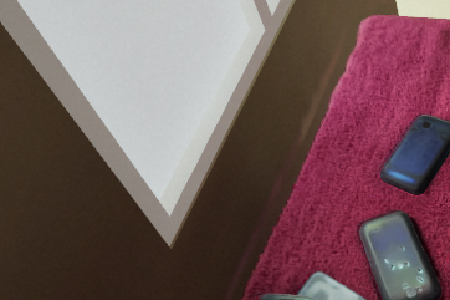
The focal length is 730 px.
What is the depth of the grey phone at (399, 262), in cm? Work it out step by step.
Real size: about 6.1 cm
Opposite edges: (373, 273), (425, 253)
Size in pixels = sqrt((425 - 373)^2 + (273 - 253)^2) = 56 px
Distance = focal length * real size / size in pixels = 730 * 6.1 / 56 = 79.5 cm
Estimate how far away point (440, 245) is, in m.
0.80
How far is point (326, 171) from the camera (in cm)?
91.5
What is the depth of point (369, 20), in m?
1.07
